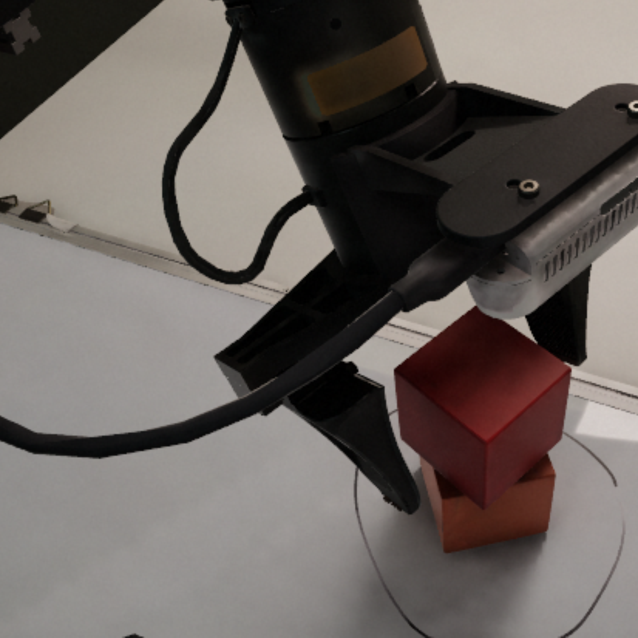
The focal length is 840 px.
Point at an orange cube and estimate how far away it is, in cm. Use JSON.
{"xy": [530, 519], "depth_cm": 37.2}
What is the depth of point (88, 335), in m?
0.490
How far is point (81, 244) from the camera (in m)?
0.549
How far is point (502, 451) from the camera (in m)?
0.317
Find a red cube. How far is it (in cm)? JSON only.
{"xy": [476, 400], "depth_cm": 31.5}
